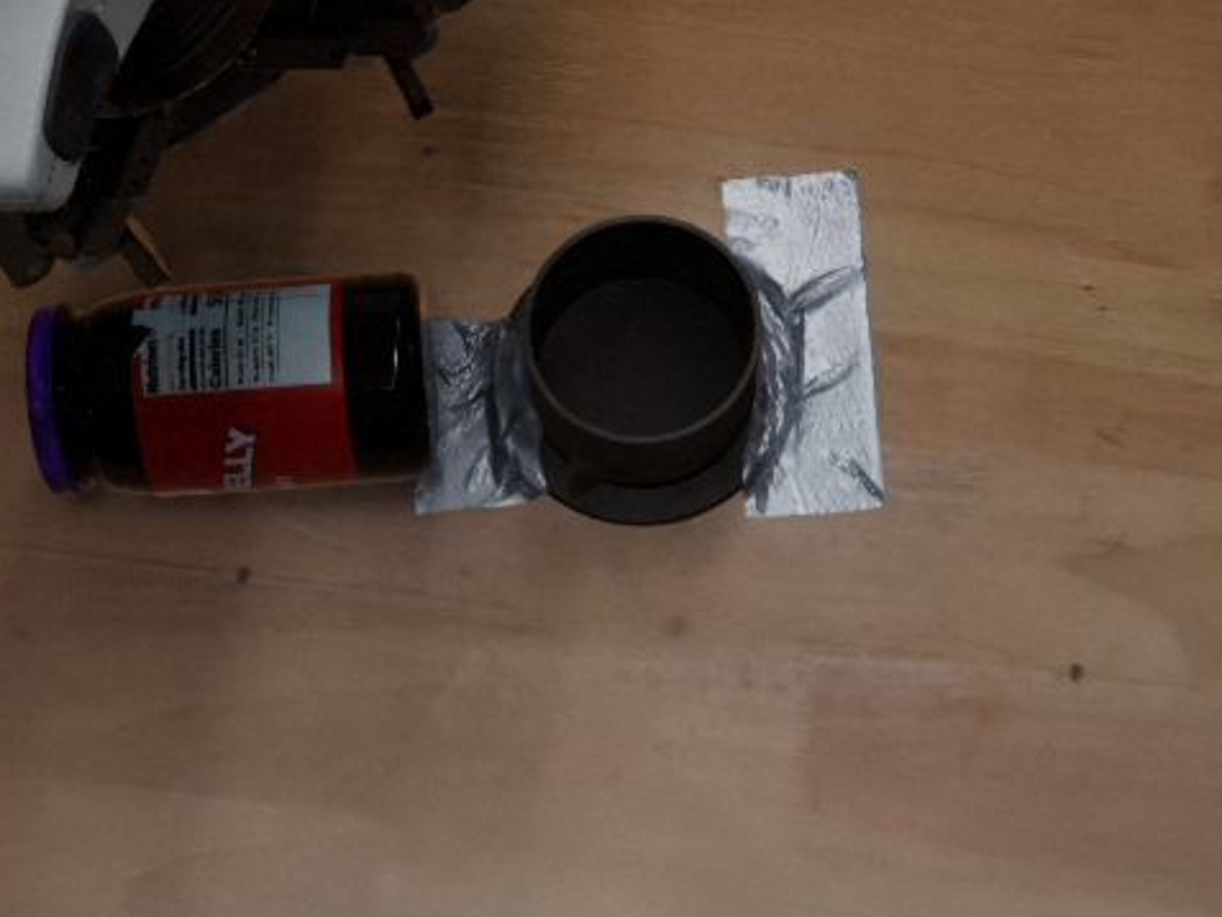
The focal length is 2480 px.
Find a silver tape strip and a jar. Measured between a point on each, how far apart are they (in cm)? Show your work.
Silver tape strip: pixel (810, 380), depth ≈ 88.1 cm
Jar: pixel (193, 411), depth ≈ 81.5 cm
Gap across the image ≈ 20.9 cm
Depth gap = 88.1 - 81.5 = 6.6 cm
Straight-line distance = sqrt(gap across the image^2 + depth gap^2) = sqrt(20.9^2 + 6.6^2) = 21.9 cm
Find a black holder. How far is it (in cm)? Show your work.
Location: (646, 357)
Opposite edges: (614, 218), (680, 522)
Apparent size = sqrt((680 - 614)^2 + (522 - 218)^2) = 311 px
True size ≈ 11.2 cm
Depth = focal length * true size / apparent size = 2480 * 11.2 / 311 = 89.3 cm
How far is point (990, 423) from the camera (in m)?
0.877
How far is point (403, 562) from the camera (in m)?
0.871
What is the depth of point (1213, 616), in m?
0.860
